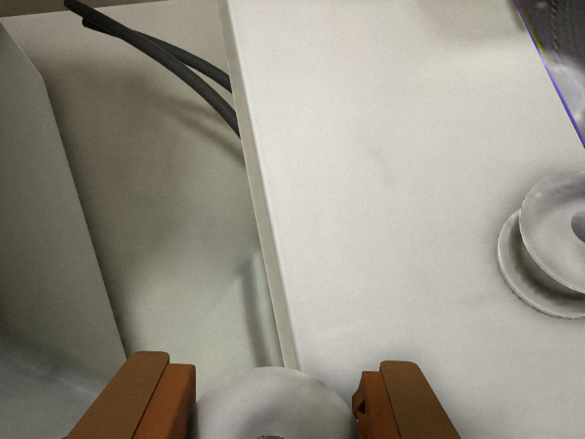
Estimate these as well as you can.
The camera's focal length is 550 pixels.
(1) i need the depth for the spot at pixel x=551, y=415
[A] 141 millimeters
[B] 242 millimeters
[C] 83 millimeters
Solution: [C]
(2) In this picture, how far from the camera is the spot at pixel x=234, y=214?
[A] 232 millimeters
[B] 461 millimeters
[C] 327 millimeters
Solution: [A]
(3) Please compare the spot at pixel x=81, y=395 and the spot at pixel x=213, y=171 and say which is nearer to the camera.
[A] the spot at pixel x=213, y=171
[B] the spot at pixel x=81, y=395
Solution: [B]
